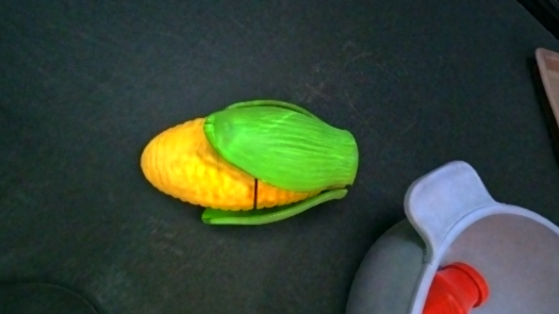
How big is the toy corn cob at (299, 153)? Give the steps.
Actual size ≈ 5.7 cm
Opposite edges: (204, 122), (356, 172)
Apparent size = √((356 - 204)² + (172 - 122)²) = 160 px
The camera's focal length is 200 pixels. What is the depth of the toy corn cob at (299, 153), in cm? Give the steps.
Distance = focal length · actual size / apparent size = 200 · 5.7 / 160 = 7.1 cm
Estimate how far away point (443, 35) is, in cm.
19.0
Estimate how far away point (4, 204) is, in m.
0.071
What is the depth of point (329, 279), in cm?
10.2
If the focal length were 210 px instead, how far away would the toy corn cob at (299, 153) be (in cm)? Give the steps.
Distance = focal length · actual size / apparent size = 210 · 5.7 / 160 = 7.5 cm
